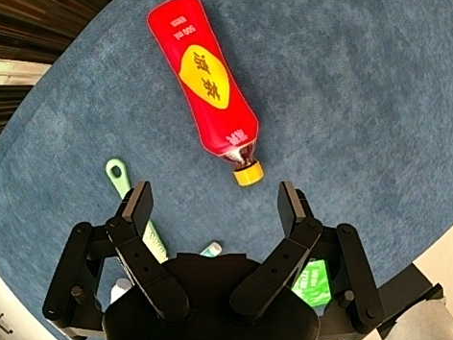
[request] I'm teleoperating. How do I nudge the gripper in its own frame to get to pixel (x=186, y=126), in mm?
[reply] left: 39; down: 14; forward: 150
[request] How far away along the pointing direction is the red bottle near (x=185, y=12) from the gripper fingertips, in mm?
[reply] 128
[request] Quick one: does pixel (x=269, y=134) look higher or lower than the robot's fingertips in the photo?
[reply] higher
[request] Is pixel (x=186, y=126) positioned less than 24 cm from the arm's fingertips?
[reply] yep
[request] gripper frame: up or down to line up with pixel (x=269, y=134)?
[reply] down
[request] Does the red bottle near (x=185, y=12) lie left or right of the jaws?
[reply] left
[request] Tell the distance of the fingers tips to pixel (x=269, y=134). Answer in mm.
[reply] 155
